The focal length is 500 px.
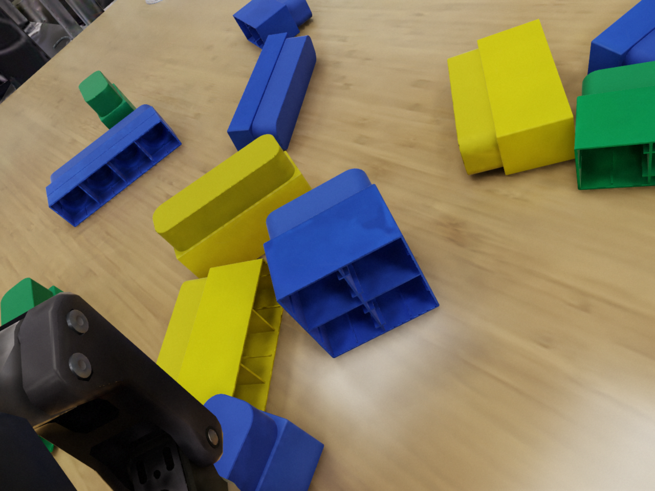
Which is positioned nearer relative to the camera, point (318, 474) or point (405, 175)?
point (318, 474)

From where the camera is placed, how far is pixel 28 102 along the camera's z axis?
2.458ft

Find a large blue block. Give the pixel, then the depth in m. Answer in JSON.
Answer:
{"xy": [356, 248], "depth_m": 0.221}

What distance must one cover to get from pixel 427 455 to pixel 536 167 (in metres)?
0.167

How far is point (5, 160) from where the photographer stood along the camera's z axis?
0.649m

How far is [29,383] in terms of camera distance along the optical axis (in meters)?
0.092

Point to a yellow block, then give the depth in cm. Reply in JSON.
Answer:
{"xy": [509, 95], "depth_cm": 28.2}

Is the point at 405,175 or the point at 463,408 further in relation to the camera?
the point at 405,175

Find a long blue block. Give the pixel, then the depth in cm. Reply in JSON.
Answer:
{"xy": [121, 172], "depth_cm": 47.9}

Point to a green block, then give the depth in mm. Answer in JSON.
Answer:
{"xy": [100, 99], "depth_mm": 483}

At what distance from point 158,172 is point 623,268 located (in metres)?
0.381

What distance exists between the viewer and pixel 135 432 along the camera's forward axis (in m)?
0.128

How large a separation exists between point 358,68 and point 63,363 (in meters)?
0.379

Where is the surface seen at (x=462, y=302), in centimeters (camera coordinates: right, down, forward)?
(6.9, 2.9, 25.5)

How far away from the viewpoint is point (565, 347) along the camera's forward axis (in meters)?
0.221

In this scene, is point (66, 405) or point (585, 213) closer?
point (66, 405)

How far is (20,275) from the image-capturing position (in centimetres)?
46.0

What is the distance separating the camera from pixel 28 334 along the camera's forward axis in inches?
3.82

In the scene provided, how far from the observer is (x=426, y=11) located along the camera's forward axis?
1.410ft

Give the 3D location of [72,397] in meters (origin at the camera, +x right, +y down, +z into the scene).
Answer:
(-0.047, 0.028, 0.093)

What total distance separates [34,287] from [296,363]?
0.219 metres
